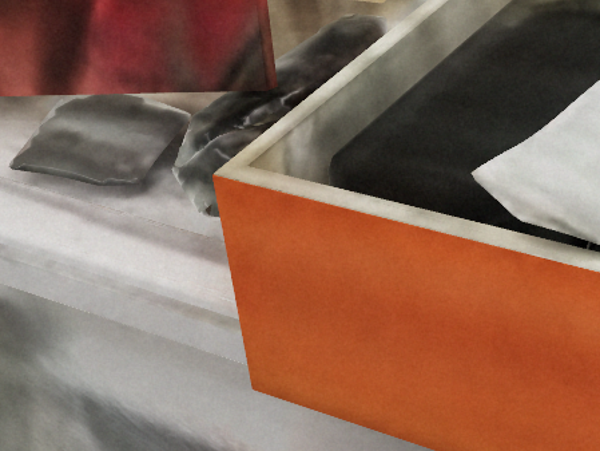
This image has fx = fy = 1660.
[request] Estimate the camera's range to the point at (259, 424).
[reply] From the lens, the point at (259, 424) is about 494 mm away.
[request] I want the one farther from the camera, the grey pouch at (127, 142) or the point at (543, 192).
[reply] In terms of distance to the camera, between the grey pouch at (127, 142) and the point at (543, 192) the larger belongs to the grey pouch at (127, 142).
[request] I'd like the distance from the camera to the point at (580, 139).
[reply] The camera depth at the point at (580, 139) is 346 mm.
[request] Identify the one closer to the camera: the point at (241, 169) or the point at (79, 300).
[reply] Between the point at (241, 169) and the point at (79, 300), the one closer to the camera is the point at (241, 169).
